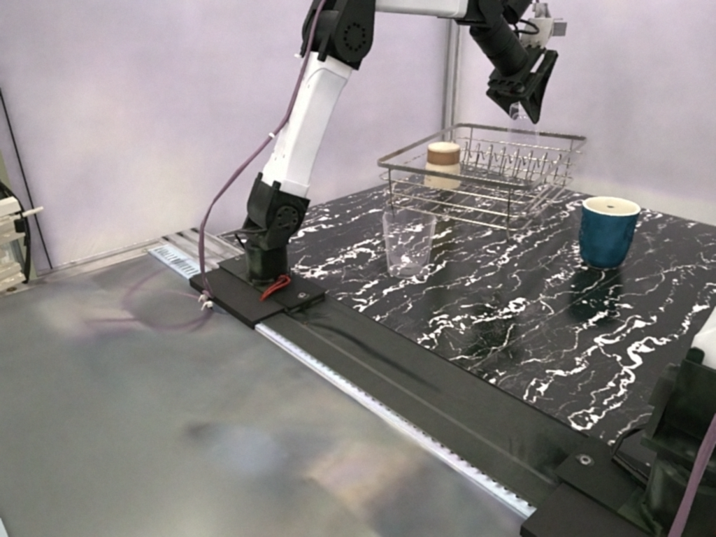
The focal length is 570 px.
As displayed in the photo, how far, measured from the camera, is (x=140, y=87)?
979mm

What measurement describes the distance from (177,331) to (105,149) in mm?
388

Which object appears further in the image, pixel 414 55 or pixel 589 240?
pixel 414 55

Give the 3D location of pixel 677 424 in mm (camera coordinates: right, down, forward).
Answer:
(250, 122, 449)

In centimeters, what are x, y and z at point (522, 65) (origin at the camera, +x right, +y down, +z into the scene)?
(28.3, -34.9, 98.6)

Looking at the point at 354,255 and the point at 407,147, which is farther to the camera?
the point at 407,147

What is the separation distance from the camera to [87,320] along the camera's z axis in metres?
0.813

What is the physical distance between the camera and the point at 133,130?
0.993 meters

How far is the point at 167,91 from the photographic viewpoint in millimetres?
1012

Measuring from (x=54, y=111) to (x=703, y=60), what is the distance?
3.738 feet

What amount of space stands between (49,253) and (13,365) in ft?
0.992

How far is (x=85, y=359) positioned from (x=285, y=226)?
313mm

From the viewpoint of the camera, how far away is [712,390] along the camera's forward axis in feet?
1.382

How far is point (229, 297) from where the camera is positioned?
84.0cm

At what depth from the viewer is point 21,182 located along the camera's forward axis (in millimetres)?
903

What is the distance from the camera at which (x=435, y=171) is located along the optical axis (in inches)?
40.71
